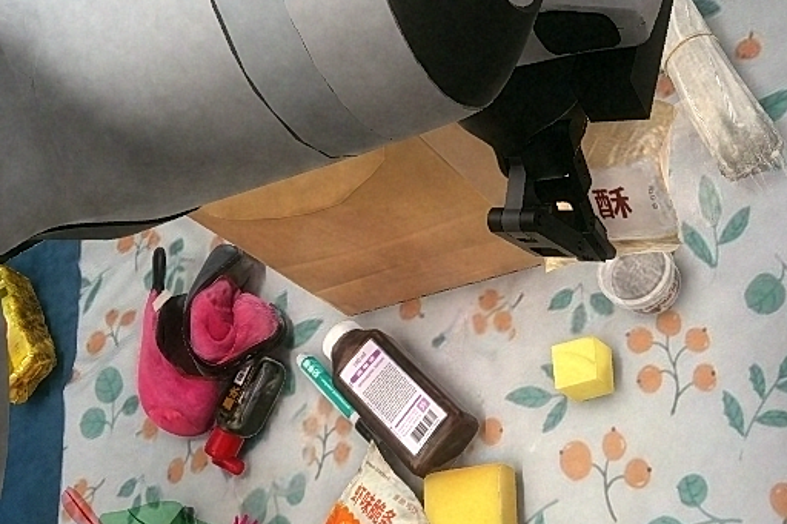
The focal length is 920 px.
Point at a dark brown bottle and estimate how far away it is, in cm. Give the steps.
Position in the image: (386, 380)
Opposite edges: (370, 428), (427, 372)
Size in the image = √((427 − 370)² + (428 − 372)²) = 80 px
Real size ≈ 6.3 cm
Depth = focal length × real size ÷ size in the image = 920 × 6.3 ÷ 80 = 72.5 cm
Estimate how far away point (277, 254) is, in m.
0.75
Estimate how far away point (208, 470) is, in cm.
85.0
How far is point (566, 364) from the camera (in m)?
0.68
